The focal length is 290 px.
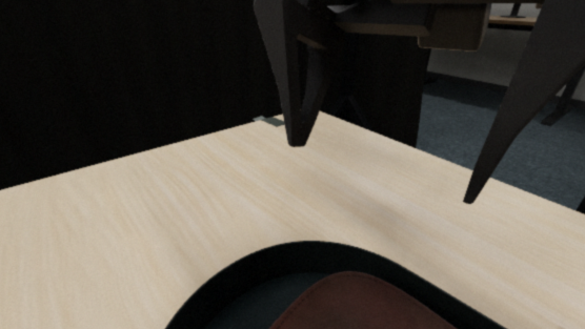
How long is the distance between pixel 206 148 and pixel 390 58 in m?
1.453

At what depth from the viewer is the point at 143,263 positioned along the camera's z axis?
0.212m

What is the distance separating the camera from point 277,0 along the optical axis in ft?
0.435

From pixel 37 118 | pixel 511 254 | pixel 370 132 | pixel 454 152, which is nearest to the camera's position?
pixel 511 254

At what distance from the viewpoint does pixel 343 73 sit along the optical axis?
1.534 metres

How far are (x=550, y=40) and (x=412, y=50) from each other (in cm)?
155.3

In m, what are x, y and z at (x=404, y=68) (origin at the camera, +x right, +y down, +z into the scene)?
(0.587, -0.500, 1.501)

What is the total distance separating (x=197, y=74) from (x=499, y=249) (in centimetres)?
132.0

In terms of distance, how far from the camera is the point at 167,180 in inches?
12.08

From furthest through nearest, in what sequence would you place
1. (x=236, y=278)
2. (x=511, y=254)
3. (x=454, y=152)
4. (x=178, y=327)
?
1. (x=454, y=152)
2. (x=511, y=254)
3. (x=236, y=278)
4. (x=178, y=327)

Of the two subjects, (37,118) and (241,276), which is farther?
(37,118)

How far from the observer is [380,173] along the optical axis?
1.046 feet

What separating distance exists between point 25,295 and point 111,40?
1195 mm

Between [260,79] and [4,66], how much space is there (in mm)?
957

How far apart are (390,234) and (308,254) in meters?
0.082

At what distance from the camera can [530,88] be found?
0.090 metres

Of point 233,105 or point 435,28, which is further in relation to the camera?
point 233,105

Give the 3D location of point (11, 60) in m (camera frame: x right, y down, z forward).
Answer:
(-0.906, -0.336, 0.948)

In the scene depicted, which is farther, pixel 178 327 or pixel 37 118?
pixel 37 118

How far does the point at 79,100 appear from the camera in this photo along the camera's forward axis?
43.64 inches

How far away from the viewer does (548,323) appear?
0.172 meters

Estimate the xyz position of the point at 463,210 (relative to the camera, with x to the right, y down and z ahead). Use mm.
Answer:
(157, 43, 264)

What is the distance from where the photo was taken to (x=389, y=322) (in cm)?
14.1
